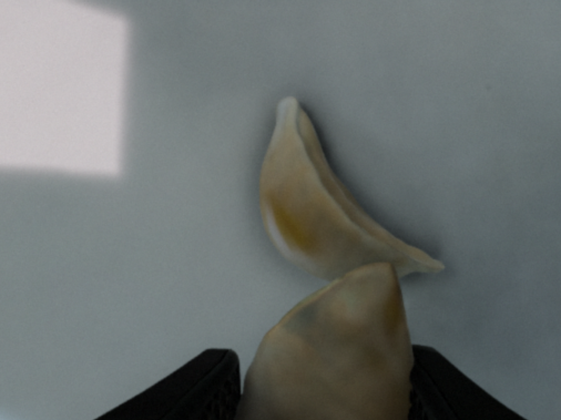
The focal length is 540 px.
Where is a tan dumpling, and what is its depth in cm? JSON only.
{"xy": [339, 225], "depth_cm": 11.8}
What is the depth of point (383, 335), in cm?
7.5
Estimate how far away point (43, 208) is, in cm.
13.6
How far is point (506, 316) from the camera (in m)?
0.159
